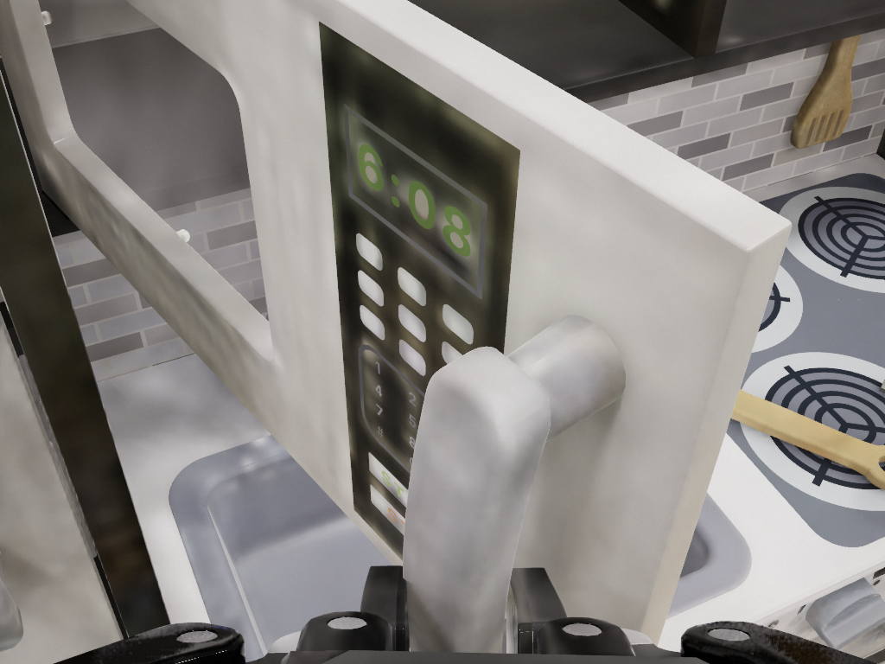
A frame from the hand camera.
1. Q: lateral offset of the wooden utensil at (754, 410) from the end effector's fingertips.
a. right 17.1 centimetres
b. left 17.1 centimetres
a
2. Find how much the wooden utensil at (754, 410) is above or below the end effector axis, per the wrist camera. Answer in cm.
up 0.5 centimetres
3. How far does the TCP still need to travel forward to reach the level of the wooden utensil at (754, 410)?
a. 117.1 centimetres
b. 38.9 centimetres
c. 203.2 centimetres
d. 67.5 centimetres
b
